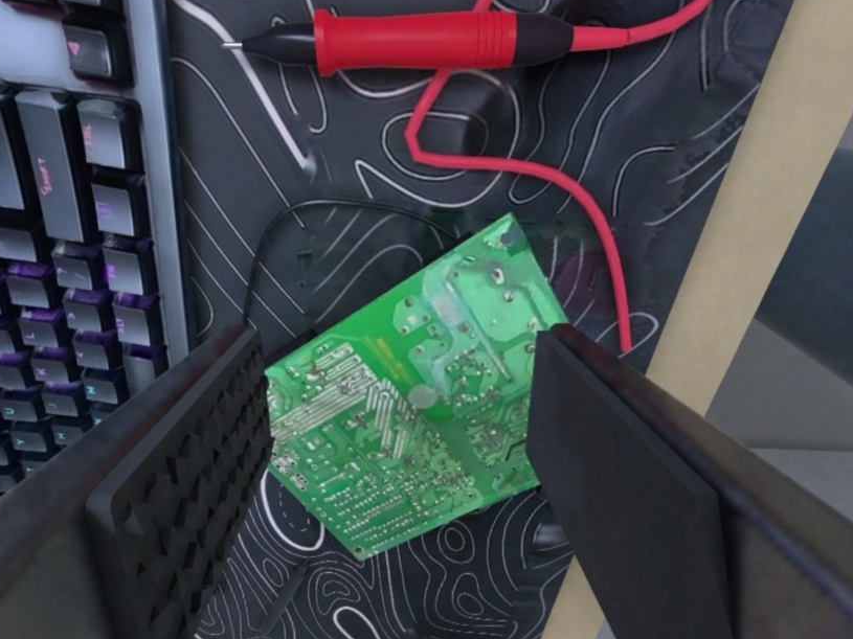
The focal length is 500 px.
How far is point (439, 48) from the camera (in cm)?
16.8
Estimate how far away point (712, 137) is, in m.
0.200
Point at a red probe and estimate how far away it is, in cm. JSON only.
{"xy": [501, 43], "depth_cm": 16.8}
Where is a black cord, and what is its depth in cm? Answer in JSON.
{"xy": [283, 215], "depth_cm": 20.7}
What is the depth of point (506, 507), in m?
0.309
